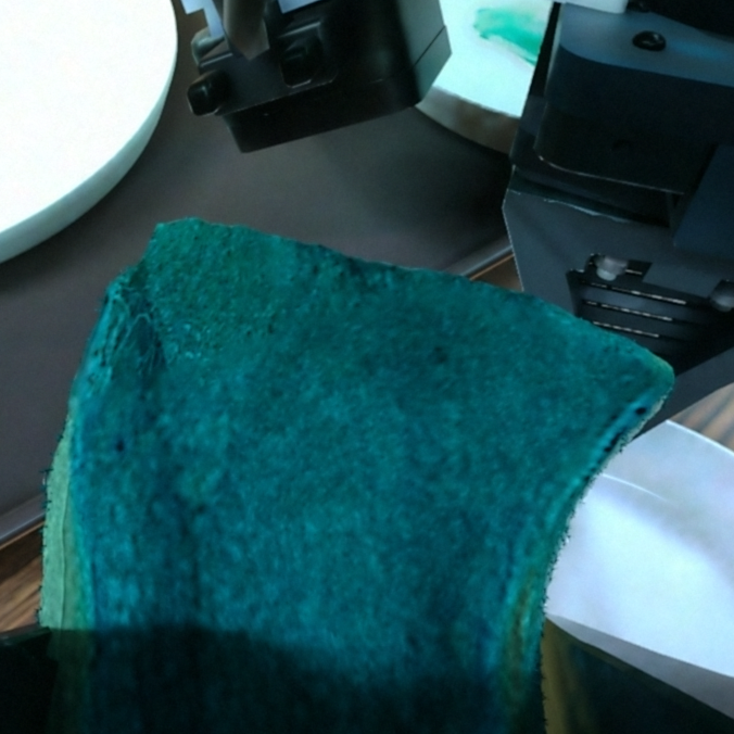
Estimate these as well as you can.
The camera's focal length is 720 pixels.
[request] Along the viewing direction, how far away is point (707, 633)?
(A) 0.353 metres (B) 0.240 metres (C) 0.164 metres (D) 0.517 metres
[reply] C
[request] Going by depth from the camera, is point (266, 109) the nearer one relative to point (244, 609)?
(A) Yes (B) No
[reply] B
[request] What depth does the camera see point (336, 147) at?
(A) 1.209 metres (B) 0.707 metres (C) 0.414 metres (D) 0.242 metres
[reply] D
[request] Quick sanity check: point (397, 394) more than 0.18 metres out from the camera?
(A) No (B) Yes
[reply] A
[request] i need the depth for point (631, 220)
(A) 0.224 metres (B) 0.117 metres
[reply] B
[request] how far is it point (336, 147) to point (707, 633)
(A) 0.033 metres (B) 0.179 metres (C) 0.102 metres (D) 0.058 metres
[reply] B
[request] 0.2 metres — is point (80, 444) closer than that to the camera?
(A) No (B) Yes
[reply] B
